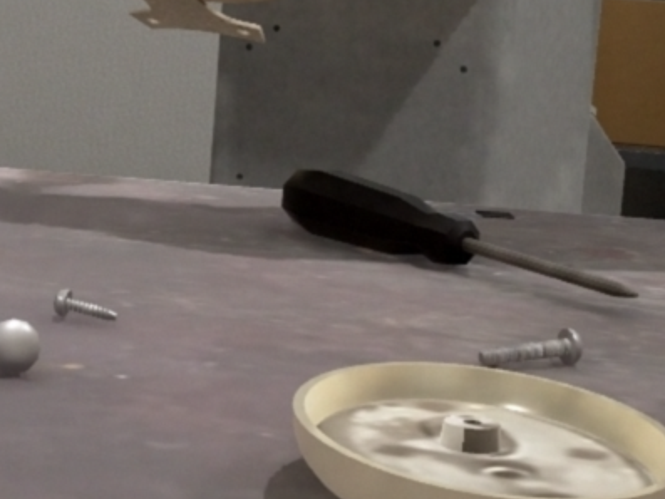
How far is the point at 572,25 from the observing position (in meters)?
1.134

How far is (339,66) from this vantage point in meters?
1.094

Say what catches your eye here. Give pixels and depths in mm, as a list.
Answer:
- black handled screwdriver (307, 201): 594 mm
- round cream cap (376, 429): 314 mm

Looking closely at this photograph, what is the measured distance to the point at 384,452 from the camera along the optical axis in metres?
0.300

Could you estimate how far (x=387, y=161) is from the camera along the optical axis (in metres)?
1.086

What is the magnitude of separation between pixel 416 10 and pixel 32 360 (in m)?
0.721

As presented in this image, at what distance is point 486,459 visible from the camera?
301mm

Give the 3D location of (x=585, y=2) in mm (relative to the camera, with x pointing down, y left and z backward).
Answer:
(-148, -151, -1149)

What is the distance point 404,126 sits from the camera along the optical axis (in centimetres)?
107.9

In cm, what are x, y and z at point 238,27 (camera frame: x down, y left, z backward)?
(-10.6, 4.5, -92.0)

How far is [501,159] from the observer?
1063 millimetres

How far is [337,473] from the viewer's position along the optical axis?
0.275 meters
